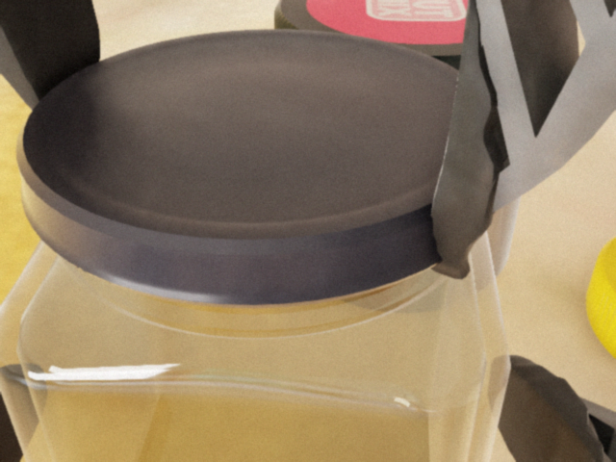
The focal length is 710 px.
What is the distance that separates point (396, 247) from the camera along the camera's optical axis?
0.271ft

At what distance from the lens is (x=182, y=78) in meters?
0.118

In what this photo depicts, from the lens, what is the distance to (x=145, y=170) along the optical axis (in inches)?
3.66

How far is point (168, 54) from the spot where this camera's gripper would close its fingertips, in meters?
0.064

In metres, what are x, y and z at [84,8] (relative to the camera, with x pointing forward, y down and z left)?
(0.120, -0.038, 0.038)

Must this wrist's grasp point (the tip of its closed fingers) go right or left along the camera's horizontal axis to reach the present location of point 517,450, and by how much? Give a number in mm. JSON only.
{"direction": "right", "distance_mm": 41}

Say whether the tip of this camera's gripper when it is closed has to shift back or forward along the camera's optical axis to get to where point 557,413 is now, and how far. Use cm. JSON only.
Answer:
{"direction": "back", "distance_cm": 2.1}

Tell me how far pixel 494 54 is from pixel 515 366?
0.222ft

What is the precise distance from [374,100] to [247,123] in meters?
0.021

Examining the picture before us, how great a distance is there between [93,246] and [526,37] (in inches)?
2.10

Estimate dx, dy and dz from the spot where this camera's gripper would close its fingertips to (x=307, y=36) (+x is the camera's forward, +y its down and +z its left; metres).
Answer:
(0.007, -0.066, -0.007)

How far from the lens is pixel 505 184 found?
0.076 metres

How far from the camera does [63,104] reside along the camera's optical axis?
0.108 m

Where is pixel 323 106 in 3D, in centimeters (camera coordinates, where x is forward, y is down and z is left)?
(10.8, -1.9, -0.2)

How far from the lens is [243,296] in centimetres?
8.1

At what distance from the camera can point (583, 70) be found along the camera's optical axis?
2.46 inches

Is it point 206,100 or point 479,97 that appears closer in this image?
point 479,97

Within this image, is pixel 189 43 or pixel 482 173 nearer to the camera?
pixel 482 173

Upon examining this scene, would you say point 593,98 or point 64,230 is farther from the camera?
point 64,230

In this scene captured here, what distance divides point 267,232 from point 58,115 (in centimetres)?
4.5

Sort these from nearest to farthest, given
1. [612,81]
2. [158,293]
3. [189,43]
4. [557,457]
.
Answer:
[612,81] → [158,293] → [557,457] → [189,43]

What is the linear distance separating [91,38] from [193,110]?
3.0 centimetres

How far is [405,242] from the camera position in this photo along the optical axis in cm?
8.3

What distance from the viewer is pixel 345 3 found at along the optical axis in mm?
202

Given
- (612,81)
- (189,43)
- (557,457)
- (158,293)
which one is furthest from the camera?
(189,43)

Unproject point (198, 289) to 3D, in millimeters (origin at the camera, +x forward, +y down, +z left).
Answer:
(81, 7, 13)
